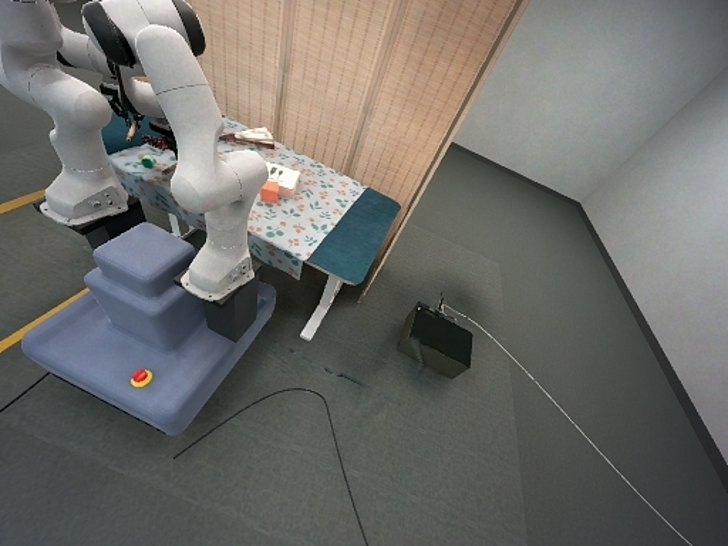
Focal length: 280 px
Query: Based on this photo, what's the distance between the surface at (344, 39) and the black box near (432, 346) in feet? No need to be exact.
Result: 6
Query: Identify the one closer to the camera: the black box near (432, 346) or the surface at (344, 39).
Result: surface at (344, 39)
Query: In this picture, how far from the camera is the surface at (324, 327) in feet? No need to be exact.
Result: 6
